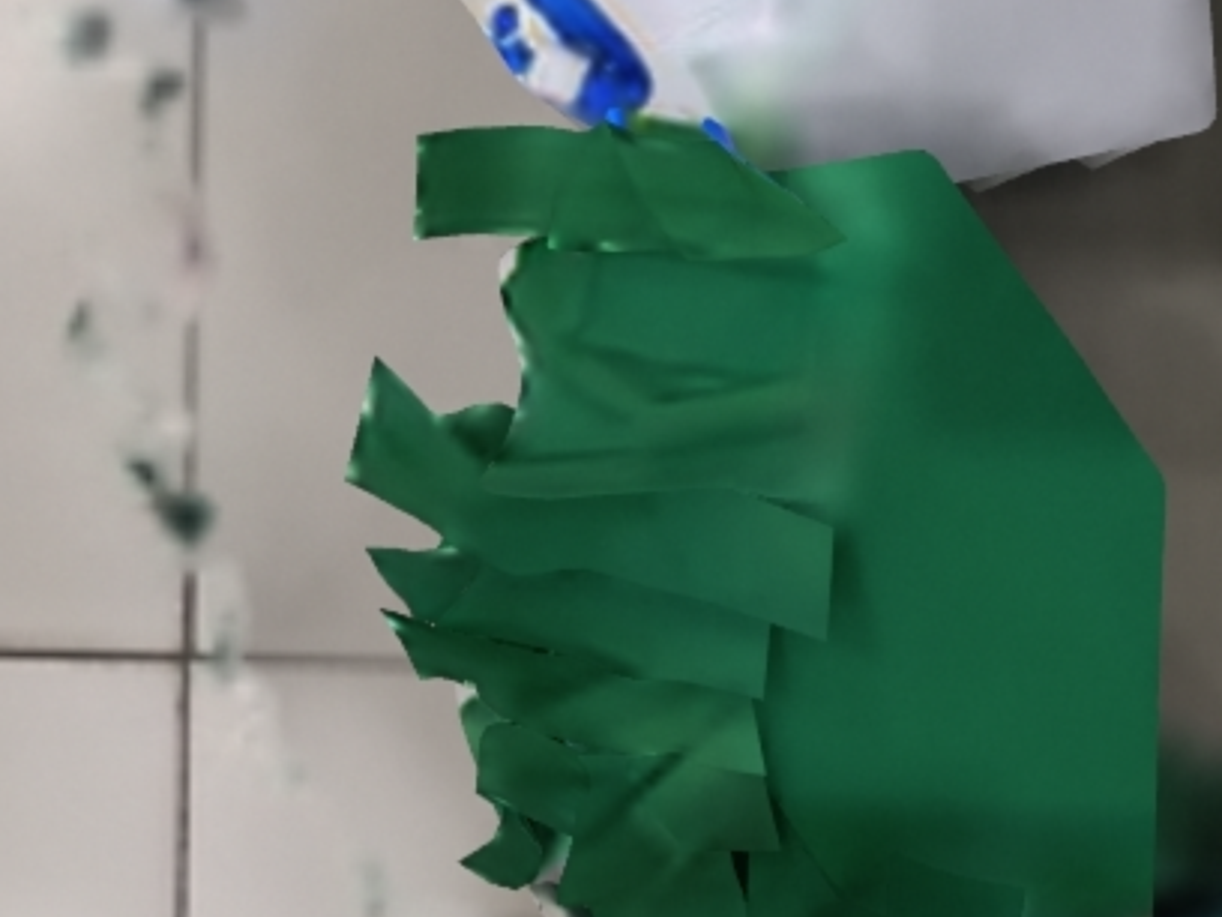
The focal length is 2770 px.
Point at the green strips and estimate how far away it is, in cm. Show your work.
Pixel: (711, 777)
Opposite edges: (401, 599), (1161, 623)
Span in pixels = sqrt((1161 - 401)^2 + (623 - 599)^2) = 760 px
Actual span: about 20.8 cm
Distance = focal length * actual span / span in pixels = 2770 * 20.8 / 760 = 75.8 cm
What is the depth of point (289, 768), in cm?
113.5
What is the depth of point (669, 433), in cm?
71.1
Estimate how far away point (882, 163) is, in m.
0.666
